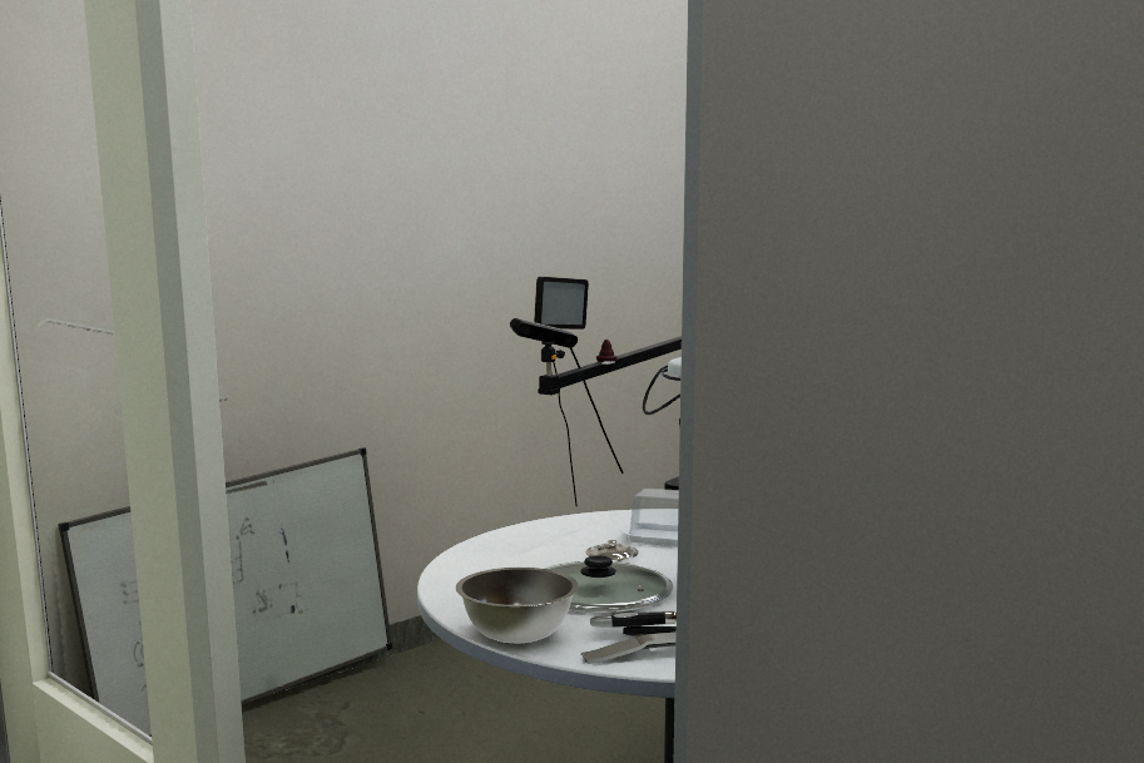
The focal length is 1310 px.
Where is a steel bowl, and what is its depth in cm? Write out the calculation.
Location: (499, 608)
Endpoints: (463, 605), (569, 605)
Apparent size = 569 − 463 = 106 px
True size ≈ 15.7 cm
Depth = focal length × true size / apparent size = 1310 × 15.7 / 106 = 194.0 cm
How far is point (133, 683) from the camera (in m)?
3.337
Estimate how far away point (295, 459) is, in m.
3.607
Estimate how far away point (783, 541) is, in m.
1.197
